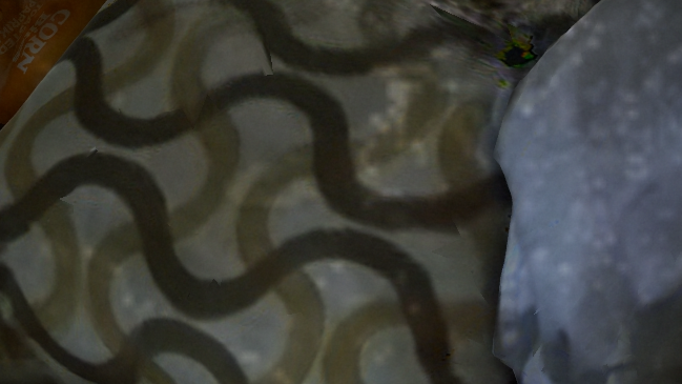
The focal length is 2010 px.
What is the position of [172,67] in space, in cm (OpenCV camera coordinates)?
(-10.7, -7.9, 128.0)

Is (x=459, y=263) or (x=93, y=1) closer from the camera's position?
(x=459, y=263)

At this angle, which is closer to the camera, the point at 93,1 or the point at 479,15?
the point at 479,15

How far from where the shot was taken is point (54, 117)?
1303mm

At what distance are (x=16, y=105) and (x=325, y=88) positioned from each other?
27.2cm

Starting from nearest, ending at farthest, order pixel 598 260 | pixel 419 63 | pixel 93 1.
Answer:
pixel 598 260 → pixel 419 63 → pixel 93 1

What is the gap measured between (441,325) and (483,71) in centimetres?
17.3

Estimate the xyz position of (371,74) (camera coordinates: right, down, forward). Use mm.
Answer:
(19, -72, 1225)

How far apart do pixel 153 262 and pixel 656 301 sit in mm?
313

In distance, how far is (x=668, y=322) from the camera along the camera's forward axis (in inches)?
43.05

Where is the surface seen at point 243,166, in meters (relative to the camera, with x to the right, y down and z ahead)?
(-0.059, -0.015, 1.218)

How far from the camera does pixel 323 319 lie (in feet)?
3.785

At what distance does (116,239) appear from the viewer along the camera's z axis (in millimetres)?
1239

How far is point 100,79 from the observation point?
129.9cm

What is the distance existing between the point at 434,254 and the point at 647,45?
18.5cm

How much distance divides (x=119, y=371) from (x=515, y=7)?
34.1 centimetres

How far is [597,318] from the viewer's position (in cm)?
110.2

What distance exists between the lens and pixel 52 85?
4.366 feet

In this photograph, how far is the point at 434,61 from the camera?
4.032 feet

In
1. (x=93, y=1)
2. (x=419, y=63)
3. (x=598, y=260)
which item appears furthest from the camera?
(x=93, y=1)

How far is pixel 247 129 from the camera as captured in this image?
4.041 ft

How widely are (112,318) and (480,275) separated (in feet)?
0.779
